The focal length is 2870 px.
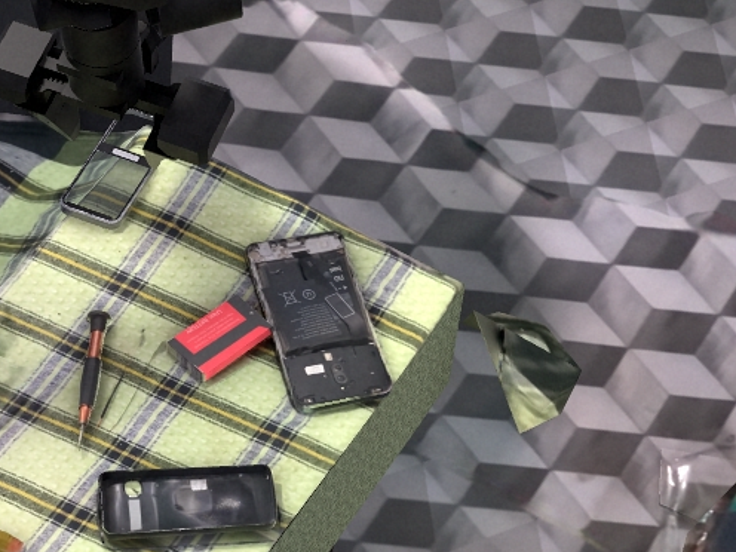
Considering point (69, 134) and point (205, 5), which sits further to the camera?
point (69, 134)

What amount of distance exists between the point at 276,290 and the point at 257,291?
0.015 meters

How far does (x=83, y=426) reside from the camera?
2092mm

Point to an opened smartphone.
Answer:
[293, 278]

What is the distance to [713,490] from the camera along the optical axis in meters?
2.707

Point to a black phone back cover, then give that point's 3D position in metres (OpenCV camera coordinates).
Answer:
(175, 503), at (-0.138, 0.163, 2.058)

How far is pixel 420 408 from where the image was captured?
2.260 meters

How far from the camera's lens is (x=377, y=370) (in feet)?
7.049

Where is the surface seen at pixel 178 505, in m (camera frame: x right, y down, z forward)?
(-0.136, 0.164, 2.058)

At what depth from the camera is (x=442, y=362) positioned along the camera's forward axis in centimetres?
226.0

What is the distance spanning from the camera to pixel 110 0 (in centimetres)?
202.8

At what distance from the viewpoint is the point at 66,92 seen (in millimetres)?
2148

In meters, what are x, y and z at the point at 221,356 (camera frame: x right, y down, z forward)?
(-0.109, 0.060, 2.142)

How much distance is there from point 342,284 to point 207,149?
15.4 centimetres

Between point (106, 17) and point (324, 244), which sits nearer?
point (106, 17)

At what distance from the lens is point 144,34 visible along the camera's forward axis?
2.133 metres

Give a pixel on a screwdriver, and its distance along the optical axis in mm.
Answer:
(94, 319), 2156 mm

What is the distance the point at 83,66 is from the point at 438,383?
0.397 metres

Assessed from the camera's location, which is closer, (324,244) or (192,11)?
(192,11)

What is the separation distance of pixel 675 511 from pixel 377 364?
0.623 m
